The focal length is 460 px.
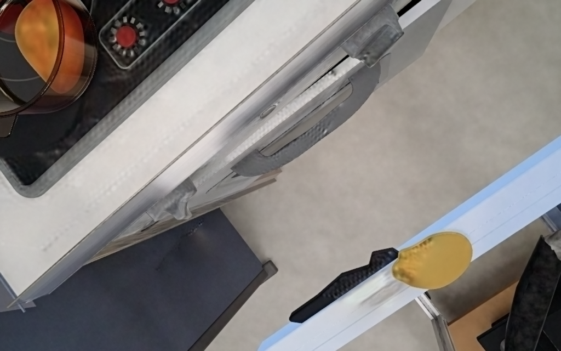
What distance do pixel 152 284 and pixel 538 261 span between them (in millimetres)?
597

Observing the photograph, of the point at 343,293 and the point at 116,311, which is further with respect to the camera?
the point at 116,311

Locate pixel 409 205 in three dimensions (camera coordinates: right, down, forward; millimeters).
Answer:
(255, 59, 907)

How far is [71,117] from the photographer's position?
27.9 cm

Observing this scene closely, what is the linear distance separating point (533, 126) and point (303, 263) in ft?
1.691

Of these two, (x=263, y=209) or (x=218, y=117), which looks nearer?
(x=218, y=117)

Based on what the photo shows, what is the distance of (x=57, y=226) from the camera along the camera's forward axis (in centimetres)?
29.2

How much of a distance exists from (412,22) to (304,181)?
0.611 m

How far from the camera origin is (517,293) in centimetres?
14.2

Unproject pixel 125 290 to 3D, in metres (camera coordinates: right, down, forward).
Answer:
(-0.206, 0.153, 0.608)

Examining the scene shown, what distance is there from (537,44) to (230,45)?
78.0 centimetres

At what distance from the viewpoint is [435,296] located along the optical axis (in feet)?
2.990

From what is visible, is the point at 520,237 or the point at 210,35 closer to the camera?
the point at 210,35

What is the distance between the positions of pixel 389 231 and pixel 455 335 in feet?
0.728

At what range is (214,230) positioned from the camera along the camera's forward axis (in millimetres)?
904

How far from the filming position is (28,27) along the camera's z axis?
0.249 metres

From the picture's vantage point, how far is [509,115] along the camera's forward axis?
0.856 metres

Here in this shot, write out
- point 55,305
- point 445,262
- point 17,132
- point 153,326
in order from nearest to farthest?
point 445,262 → point 17,132 → point 55,305 → point 153,326

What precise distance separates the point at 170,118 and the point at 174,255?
0.514 m

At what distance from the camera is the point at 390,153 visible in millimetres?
907

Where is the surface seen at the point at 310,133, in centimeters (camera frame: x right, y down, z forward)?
(2.7, -3.7, 40.3)

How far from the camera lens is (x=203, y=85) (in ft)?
0.867

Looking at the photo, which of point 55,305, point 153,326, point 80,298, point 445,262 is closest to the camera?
point 445,262
